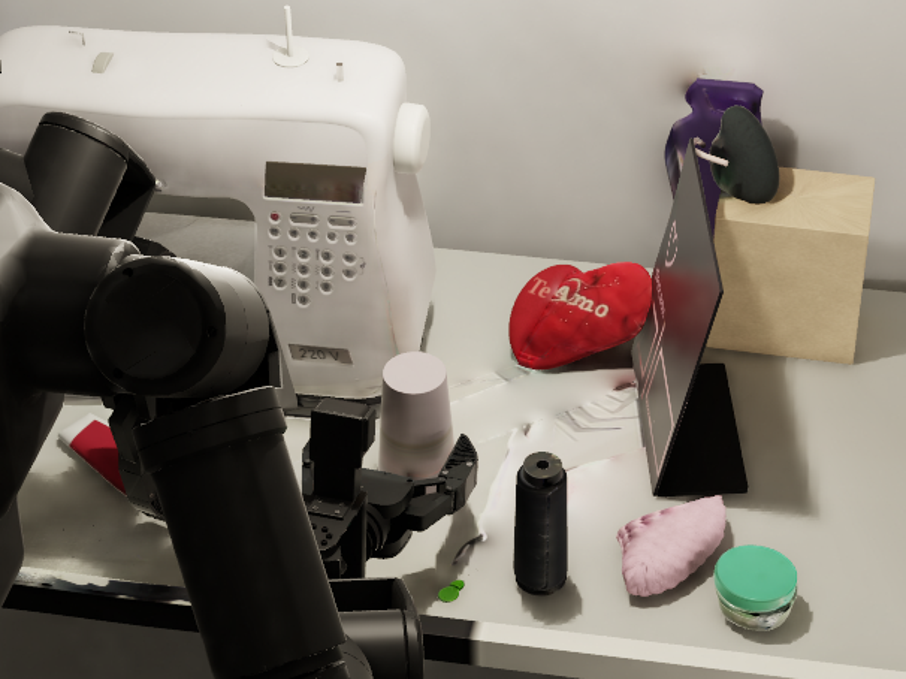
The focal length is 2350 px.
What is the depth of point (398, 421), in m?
1.995
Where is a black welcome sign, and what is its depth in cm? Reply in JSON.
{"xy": [682, 432], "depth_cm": 210.8}
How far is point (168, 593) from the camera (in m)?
1.937
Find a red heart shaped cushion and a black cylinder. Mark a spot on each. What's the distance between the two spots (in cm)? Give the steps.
Red heart shaped cushion: pixel (585, 323), depth ≈ 215.7 cm
Black cylinder: pixel (543, 558), depth ≈ 193.1 cm
Difference across the image ≈ 19.6 cm
Depth difference = 215.7 − 193.1 = 22.6 cm
Distance = √(difference across the image² + depth difference²) = √(19.6² + 22.6²) = 29.9 cm
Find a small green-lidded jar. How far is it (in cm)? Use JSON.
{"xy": [770, 618], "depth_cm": 191.8}
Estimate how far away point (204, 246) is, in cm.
217.6
